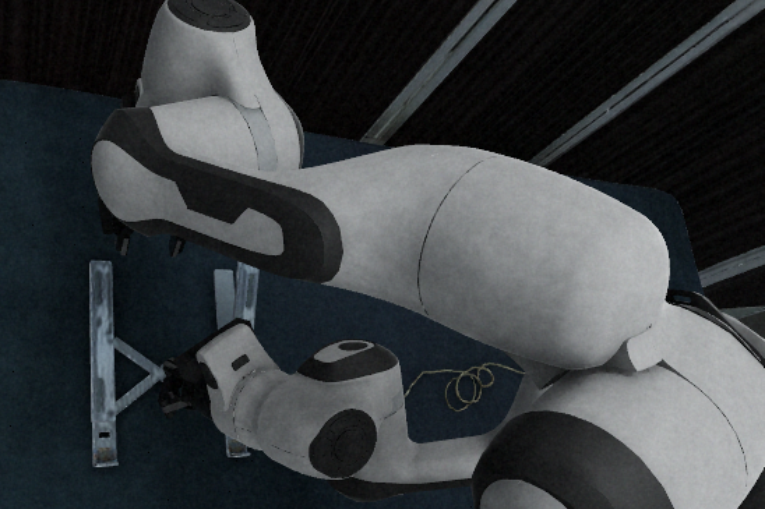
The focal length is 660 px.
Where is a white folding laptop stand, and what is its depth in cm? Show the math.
Location: (101, 423)
Edge pixels: (90, 364), (153, 363)
Span in pixels = sqrt((153 - 90)**2 + (364 - 363)**2) = 63 px
Real span ~ 7.9 cm
Distance from the camera = focal length * real span / span in pixels = 660 * 7.9 / 63 = 82.8 cm
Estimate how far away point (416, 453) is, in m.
0.723
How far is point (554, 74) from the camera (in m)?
1.655
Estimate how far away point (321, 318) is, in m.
1.005
